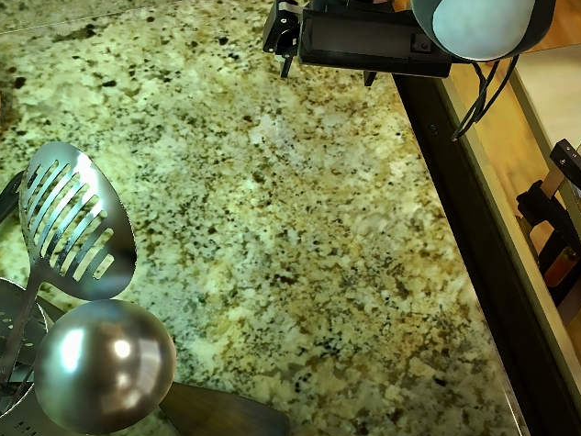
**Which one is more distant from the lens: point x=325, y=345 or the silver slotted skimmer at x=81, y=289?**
Point x=325, y=345.

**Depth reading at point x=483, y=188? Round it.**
90 cm.

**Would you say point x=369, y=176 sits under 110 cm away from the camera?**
Yes.

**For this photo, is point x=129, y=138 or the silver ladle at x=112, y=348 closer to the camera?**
The silver ladle at x=112, y=348.

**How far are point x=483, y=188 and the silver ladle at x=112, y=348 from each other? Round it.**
56 cm.

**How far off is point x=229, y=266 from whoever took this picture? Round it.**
77 cm.

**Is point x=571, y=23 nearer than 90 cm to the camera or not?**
No.

